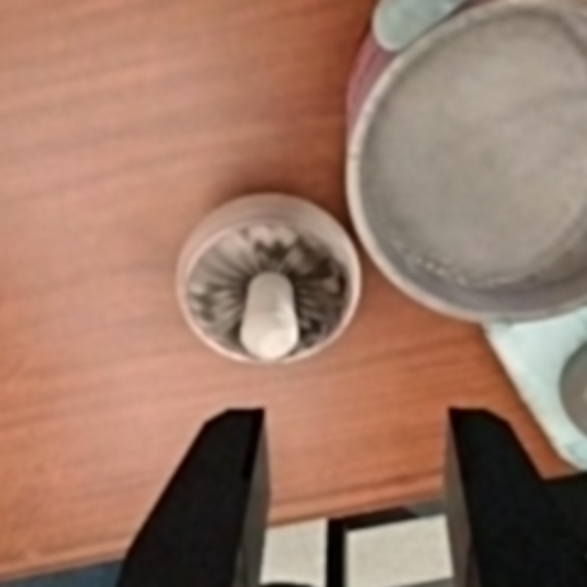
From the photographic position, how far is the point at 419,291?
0.479 ft

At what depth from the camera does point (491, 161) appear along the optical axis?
13.9 cm

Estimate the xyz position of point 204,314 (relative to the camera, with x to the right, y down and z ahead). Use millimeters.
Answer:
(-22, 4, 189)

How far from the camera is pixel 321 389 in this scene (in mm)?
231

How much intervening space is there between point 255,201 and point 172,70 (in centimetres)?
3.9

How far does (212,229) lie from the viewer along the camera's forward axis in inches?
6.99

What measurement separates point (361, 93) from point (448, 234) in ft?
0.112

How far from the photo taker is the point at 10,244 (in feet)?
0.692

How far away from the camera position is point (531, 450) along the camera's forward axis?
23.9cm

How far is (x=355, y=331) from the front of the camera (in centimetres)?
21.9

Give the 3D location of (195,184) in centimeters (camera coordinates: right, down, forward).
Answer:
(-2.6, -3.0, 19.8)

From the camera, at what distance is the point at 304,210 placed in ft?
0.586

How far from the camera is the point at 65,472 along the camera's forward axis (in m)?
0.255

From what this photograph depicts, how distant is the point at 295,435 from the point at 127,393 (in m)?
0.053

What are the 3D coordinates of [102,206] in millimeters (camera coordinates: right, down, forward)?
(-51, -24, 203)

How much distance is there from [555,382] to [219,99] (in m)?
0.123
